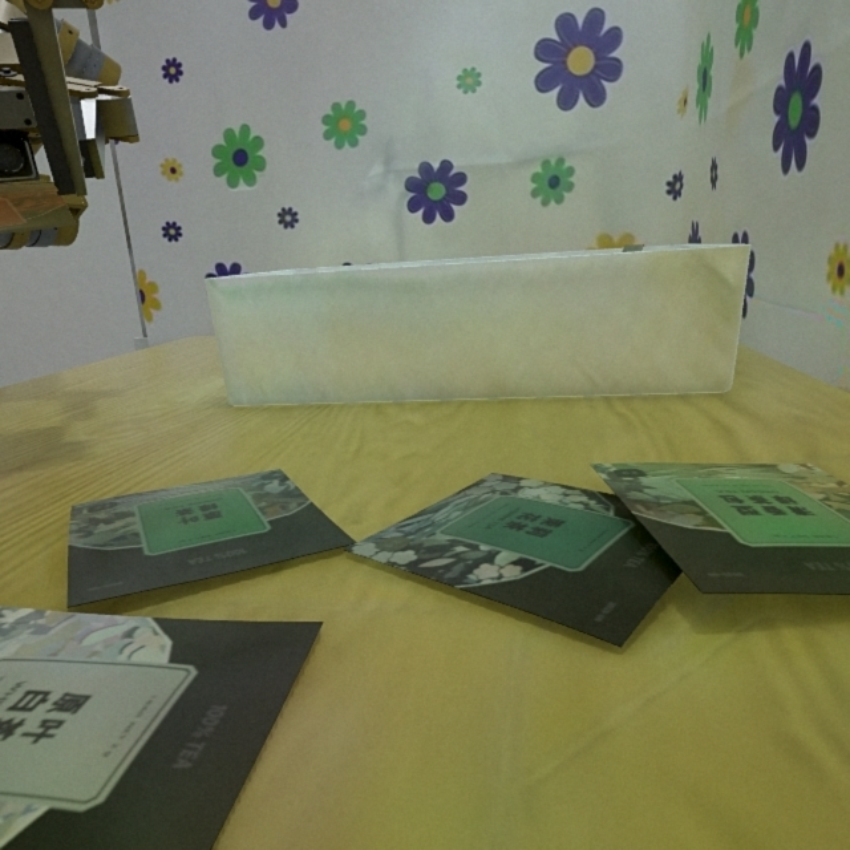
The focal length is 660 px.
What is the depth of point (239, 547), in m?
0.198
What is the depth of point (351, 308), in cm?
38.1
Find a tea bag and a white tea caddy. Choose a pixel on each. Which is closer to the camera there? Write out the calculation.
Tea bag: pixel (523, 565), depth ≈ 17.4 cm
White tea caddy: pixel (675, 303), depth ≈ 35.3 cm
Compare the depths: 17.4 < 35.3
Answer: tea bag
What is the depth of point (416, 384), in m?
0.389
